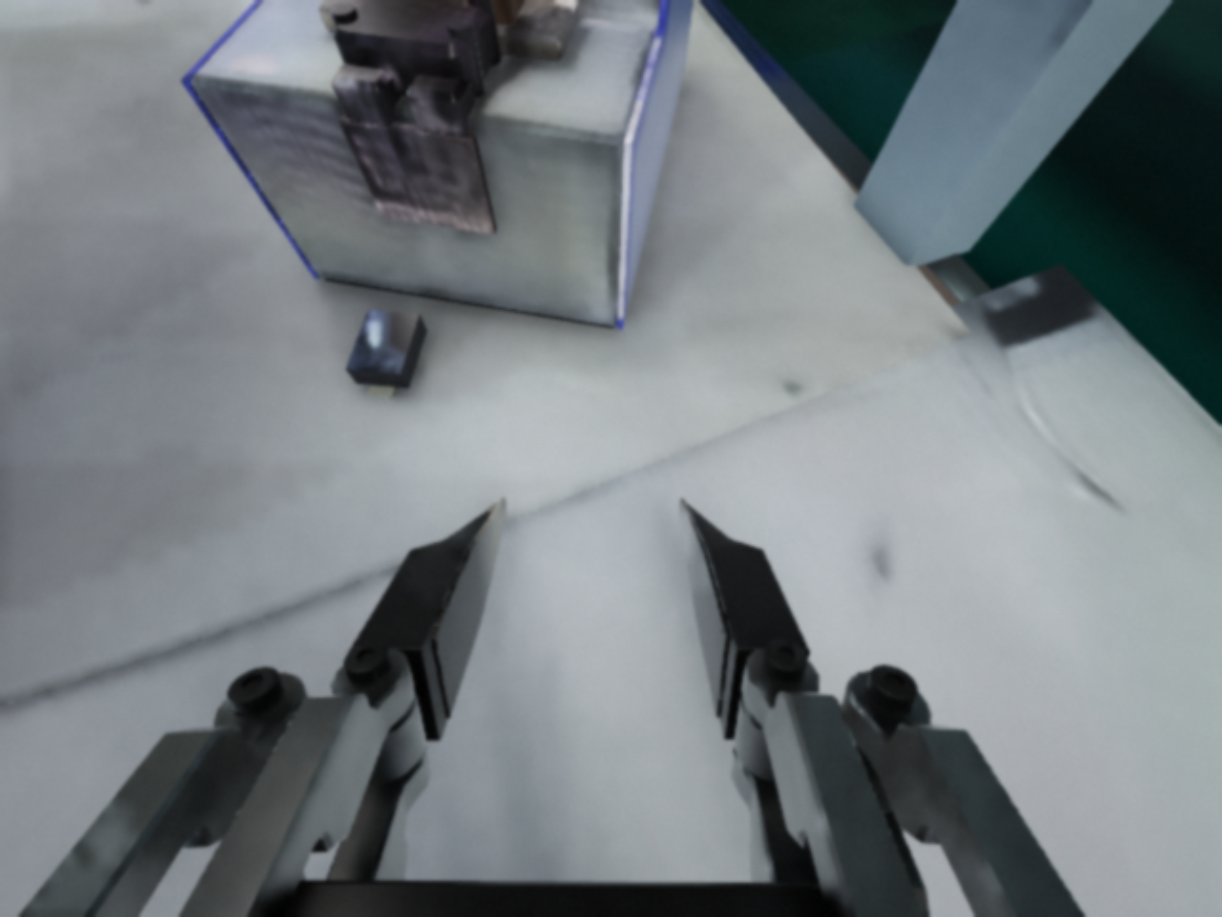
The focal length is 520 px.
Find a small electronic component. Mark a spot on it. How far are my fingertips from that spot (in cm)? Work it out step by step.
Where the fingertips would meet: at (592, 507), depth ≈ 13.6 cm
Small electronic component: at (392, 354), depth ≈ 18.1 cm
Forward = object depth − fingertip depth = 18.1 − 13.6 = 4.5 cm
Right of the fingertips ≈ -7.1 cm
Down from the fingertips ≈ -4.9 cm
Total distance = √(forward² + right² + down²) = √(4.5² + (-7.1)² + (-4.9)²) = 9.7 cm
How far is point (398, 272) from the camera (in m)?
0.193
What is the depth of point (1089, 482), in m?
0.177
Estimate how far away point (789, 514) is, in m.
0.171
